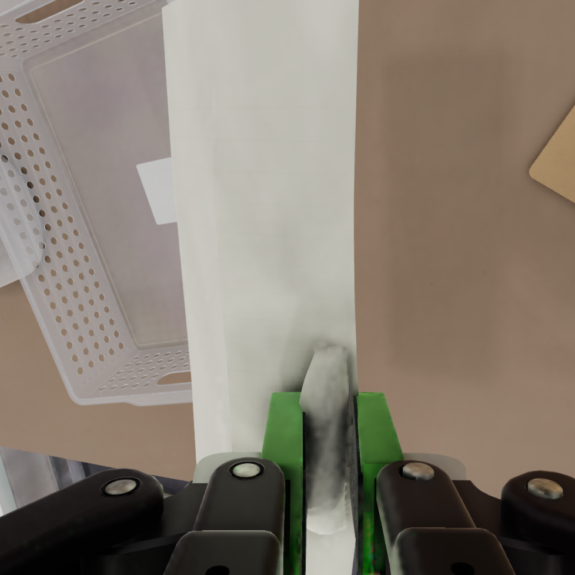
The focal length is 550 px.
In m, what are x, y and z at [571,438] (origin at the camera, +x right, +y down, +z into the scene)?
(0.204, 0.108, 0.387)

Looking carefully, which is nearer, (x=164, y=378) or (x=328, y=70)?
(x=328, y=70)

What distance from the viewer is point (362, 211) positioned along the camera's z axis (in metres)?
0.387

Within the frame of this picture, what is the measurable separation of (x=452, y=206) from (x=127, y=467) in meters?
0.438

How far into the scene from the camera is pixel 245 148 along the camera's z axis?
121 millimetres

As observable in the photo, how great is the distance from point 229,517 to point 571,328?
0.344 m

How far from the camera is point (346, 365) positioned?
0.412 feet

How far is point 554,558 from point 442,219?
0.310 m

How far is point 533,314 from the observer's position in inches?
14.38

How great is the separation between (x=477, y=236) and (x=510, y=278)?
0.120 feet

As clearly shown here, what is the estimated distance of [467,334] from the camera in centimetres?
39.0

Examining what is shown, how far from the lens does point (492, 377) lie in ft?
1.295

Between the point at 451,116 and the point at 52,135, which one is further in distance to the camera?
the point at 52,135

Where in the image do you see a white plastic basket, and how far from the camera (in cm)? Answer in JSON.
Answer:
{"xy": [93, 98], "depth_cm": 44.1}

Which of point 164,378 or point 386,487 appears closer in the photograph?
point 386,487

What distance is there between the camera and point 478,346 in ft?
1.280

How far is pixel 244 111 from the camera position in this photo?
119 millimetres

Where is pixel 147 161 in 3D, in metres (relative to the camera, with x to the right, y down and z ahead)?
(-0.111, -0.101, 0.443)
